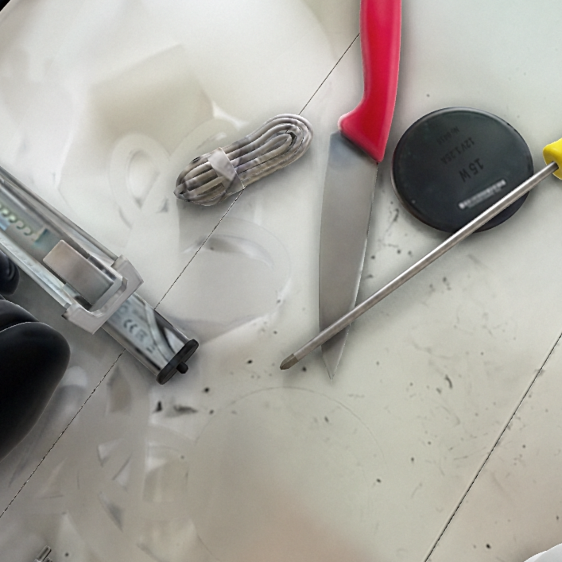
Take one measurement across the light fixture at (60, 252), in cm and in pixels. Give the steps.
True size ≈ 3.8 cm
Opposite edges: (38, 284), (80, 227)
Size in the image = √((80 − 38)² + (284 − 227)²) = 71 px
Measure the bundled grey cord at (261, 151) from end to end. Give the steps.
True size ≈ 9.5 cm
Opposite edges: (175, 197), (311, 125)
Size in the image = √((311 − 175)² + (197 − 125)²) = 154 px
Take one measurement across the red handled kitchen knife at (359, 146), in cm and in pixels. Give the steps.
True size ≈ 3.6 cm
Opposite edges: (329, 140), (384, 151)
Size in the image = √((384 − 329)² + (151 − 140)²) = 56 px
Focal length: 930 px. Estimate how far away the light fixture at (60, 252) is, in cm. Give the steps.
Depth = focal length × true size ÷ size in the image = 930 × 3.8 ÷ 71 = 49.8 cm
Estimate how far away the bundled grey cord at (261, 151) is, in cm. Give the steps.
Depth = focal length × true size ÷ size in the image = 930 × 9.5 ÷ 154 = 57.4 cm
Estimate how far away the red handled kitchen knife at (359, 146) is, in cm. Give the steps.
Depth = focal length × true size ÷ size in the image = 930 × 3.6 ÷ 56 = 59.8 cm
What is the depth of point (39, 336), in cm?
48.8
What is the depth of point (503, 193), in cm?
57.0
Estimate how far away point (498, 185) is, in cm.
57.2
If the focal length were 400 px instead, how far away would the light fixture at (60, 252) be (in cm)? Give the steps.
Depth = focal length × true size ÷ size in the image = 400 × 3.8 ÷ 71 = 21.4 cm
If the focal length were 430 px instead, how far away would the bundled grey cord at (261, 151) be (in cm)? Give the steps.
Depth = focal length × true size ÷ size in the image = 430 × 9.5 ÷ 154 = 26.5 cm
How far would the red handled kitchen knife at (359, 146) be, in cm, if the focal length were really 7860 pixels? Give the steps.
Depth = focal length × true size ÷ size in the image = 7860 × 3.6 ÷ 56 = 505.3 cm
